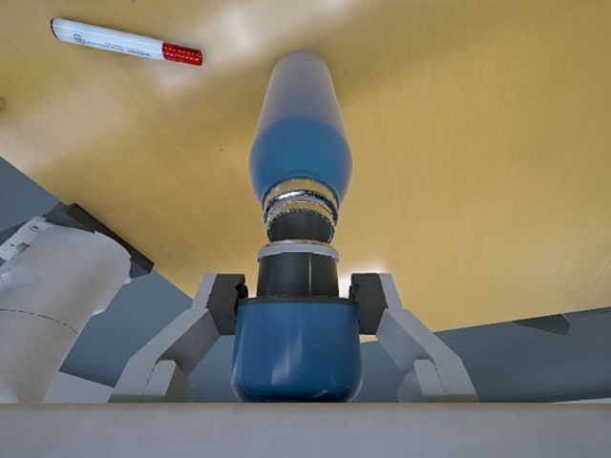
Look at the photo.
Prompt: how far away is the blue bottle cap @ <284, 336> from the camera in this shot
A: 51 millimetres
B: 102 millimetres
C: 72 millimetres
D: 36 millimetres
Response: C

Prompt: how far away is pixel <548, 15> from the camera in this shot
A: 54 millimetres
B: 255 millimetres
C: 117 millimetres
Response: B

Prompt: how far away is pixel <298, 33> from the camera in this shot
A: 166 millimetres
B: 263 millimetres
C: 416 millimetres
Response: B

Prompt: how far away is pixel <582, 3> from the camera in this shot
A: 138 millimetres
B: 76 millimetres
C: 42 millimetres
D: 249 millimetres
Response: D

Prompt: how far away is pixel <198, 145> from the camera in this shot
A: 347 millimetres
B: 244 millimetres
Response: A

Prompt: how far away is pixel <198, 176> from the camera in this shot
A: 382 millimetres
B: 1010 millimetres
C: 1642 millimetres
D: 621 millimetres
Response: A

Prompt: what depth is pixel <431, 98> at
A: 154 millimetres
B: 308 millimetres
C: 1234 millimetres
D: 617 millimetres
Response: B

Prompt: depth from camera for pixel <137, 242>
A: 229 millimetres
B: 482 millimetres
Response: B

